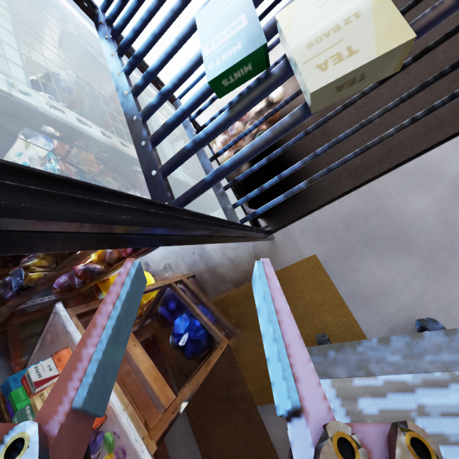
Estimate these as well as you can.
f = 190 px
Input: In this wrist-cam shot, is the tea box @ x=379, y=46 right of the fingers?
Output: yes
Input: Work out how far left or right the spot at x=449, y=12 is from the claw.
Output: 6.4 inches to the right
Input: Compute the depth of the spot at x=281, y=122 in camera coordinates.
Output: 6.3 inches
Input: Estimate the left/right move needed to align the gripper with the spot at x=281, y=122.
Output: 2.6 inches to the right
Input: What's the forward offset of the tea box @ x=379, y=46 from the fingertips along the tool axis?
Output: 3.2 inches
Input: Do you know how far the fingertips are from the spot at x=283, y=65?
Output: 7.4 inches
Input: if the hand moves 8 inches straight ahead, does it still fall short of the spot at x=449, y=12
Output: no
